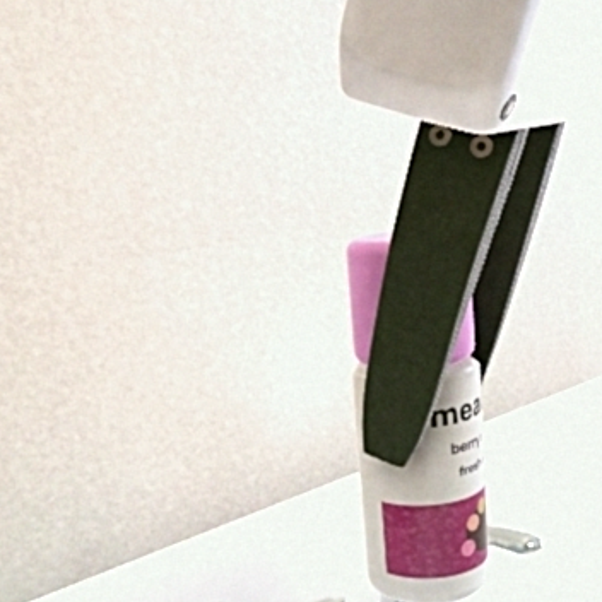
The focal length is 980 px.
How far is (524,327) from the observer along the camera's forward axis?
61.3 centimetres

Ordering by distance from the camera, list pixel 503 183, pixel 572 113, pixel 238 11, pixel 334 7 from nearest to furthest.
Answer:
pixel 503 183
pixel 572 113
pixel 238 11
pixel 334 7

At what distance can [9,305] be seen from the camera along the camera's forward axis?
39.0cm

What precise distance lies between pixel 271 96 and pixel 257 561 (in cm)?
22.0

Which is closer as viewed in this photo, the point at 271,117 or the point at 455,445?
the point at 455,445

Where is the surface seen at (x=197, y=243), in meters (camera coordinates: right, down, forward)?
(-0.048, -0.026, 0.448)

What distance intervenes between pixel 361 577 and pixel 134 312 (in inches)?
7.22

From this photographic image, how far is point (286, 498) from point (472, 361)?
0.22 meters

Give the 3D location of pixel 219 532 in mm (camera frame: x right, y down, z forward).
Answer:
(-38, 108, 450)

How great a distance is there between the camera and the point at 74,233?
40.7 centimetres

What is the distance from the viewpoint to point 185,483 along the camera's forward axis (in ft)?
1.49

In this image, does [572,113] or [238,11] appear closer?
[572,113]

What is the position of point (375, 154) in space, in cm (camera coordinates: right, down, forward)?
(3.9, -7.7, 51.9)

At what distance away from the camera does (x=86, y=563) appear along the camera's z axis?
421 millimetres

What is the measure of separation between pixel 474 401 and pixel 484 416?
307mm

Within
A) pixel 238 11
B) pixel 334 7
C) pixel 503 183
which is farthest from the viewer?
pixel 334 7

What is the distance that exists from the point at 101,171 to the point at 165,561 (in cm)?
17.1

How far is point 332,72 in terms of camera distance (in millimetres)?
495

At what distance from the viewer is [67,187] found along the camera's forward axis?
1.323 ft

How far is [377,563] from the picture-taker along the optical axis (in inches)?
12.01

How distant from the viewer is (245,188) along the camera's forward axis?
0.46 m

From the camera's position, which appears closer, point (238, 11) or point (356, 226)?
point (238, 11)

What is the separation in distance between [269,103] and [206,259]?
8.3 centimetres
